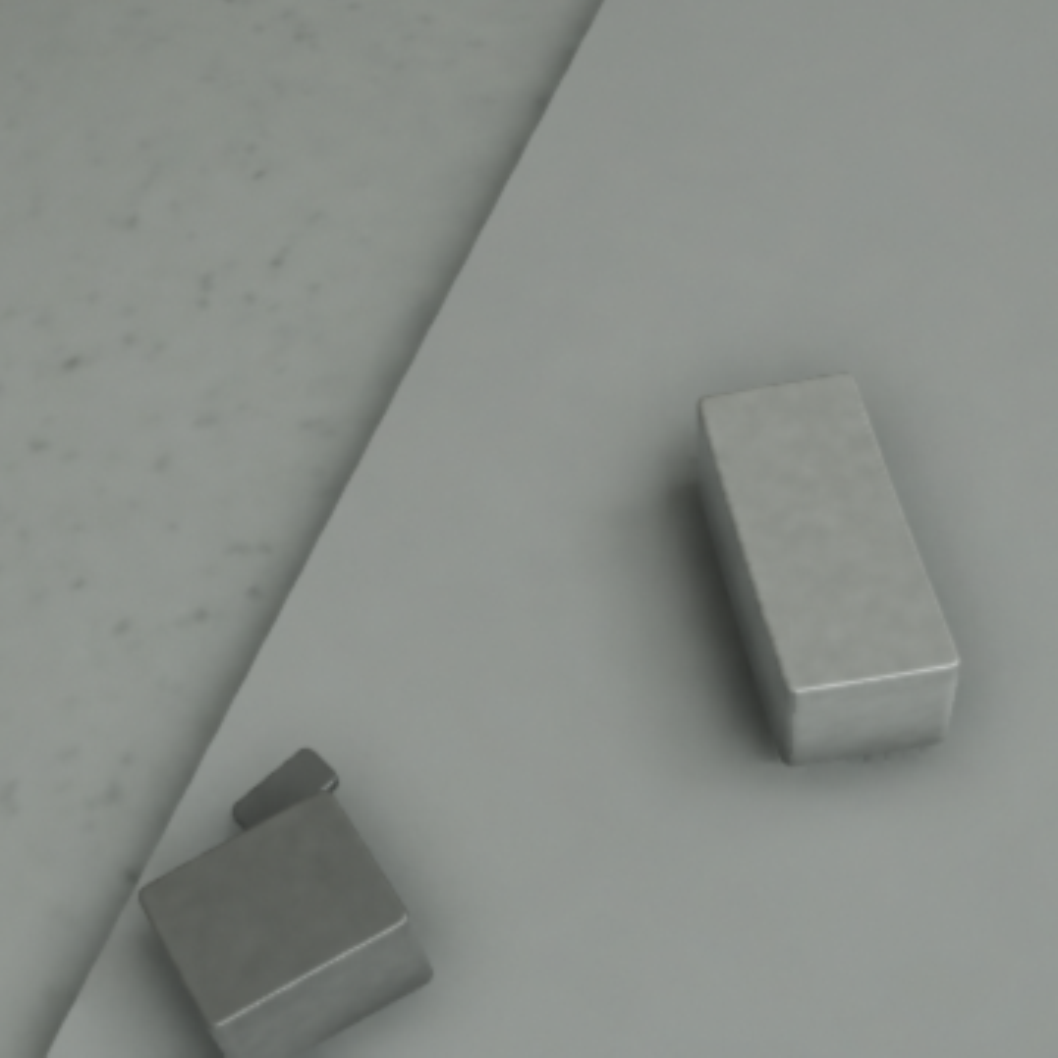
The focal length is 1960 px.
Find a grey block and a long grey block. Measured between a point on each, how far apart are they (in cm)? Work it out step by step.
Grey block: pixel (266, 947), depth ≈ 22.2 cm
Long grey block: pixel (832, 593), depth ≈ 23.1 cm
Gap across the image ≈ 7.8 cm
Depth gap = 23.1 - 22.2 = 0.9 cm
Straight-line distance = sqrt(gap across the image^2 + depth gap^2) = sqrt(7.8^2 + 0.9^2) = 7.9 cm
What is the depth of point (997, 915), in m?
0.226
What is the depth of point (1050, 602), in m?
0.247
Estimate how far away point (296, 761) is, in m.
0.252
